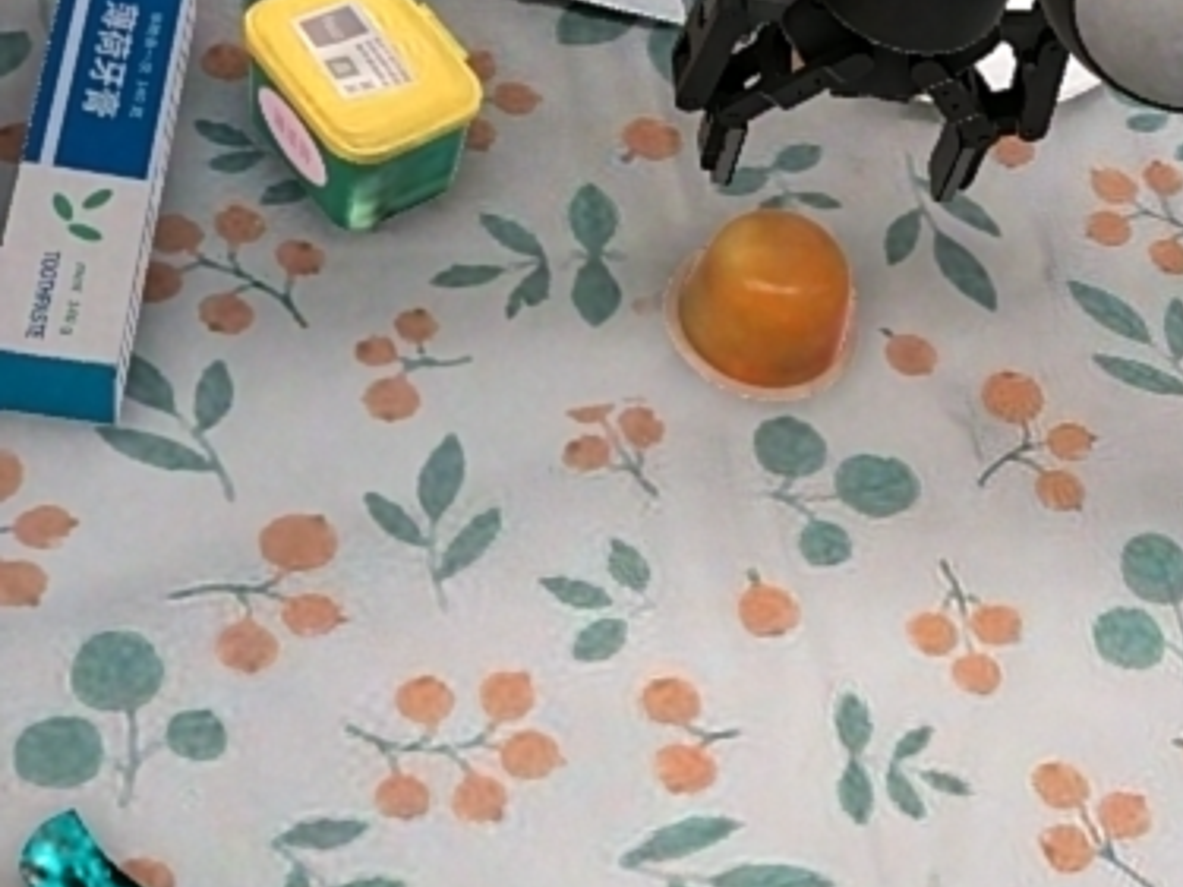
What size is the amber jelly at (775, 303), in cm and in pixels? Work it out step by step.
Physical size ≈ 8.0 cm
Opposite edges: (703, 376), (837, 243)
Size in pixels = √((837 − 703)² + (376 − 243)²) = 189 px
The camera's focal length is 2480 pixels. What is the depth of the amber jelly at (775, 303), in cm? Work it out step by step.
Depth = focal length × physical size ÷ size in pixels = 2480 × 8.0 ÷ 189 = 105.0 cm
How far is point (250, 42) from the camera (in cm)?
101.6
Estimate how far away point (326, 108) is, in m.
1.005
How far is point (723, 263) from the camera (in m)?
1.036
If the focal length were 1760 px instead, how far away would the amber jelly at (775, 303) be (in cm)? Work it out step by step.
Depth = focal length × physical size ÷ size in pixels = 1760 × 8.0 ÷ 189 = 74.5 cm
